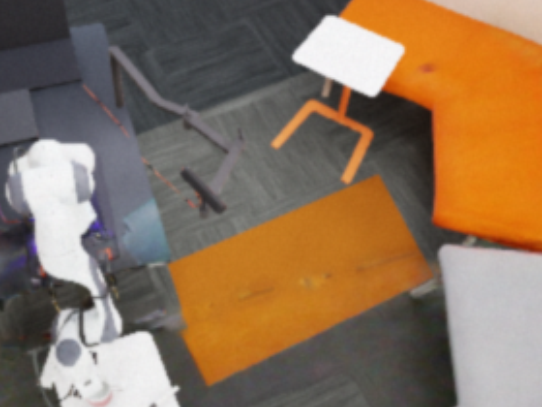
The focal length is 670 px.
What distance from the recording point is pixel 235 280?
3.15 m

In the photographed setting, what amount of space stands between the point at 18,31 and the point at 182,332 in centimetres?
147.0

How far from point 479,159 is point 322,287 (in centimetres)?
89.2

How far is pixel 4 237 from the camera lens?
7.443 ft

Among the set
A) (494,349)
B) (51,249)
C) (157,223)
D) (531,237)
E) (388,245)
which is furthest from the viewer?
(388,245)

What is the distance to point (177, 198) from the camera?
3.36 metres

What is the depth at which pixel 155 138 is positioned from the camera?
3541 millimetres

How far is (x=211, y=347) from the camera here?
9.727 feet

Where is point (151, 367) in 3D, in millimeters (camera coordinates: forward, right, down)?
(2242, -404, 555)

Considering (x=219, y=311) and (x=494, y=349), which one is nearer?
(x=494, y=349)

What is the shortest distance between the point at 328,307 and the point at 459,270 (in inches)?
24.86

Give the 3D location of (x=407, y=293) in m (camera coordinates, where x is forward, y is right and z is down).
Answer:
(3.221, 0.628, 0.420)

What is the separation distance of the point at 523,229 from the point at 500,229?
94 millimetres

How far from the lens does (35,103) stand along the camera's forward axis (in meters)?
2.59

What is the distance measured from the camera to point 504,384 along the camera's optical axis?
8.381ft

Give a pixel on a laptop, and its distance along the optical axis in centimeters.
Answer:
(28, 53), 270.5 centimeters

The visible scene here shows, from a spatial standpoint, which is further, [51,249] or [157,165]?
[157,165]

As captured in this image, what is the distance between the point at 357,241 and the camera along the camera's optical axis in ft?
10.96
